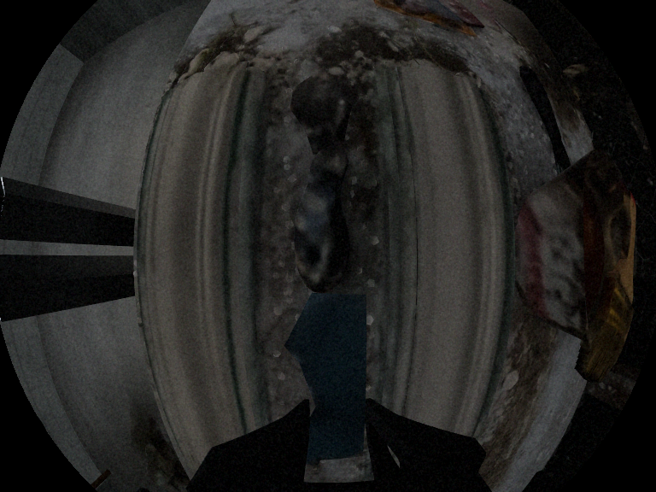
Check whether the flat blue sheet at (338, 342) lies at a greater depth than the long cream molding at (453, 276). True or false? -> False
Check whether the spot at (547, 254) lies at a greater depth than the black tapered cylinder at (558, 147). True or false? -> False
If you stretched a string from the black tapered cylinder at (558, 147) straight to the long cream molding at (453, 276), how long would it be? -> 22.4 centimetres
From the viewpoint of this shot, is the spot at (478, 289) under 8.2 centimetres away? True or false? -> False
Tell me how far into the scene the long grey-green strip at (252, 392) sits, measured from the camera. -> 14.5 centimetres
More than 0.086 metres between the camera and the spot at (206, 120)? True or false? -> True
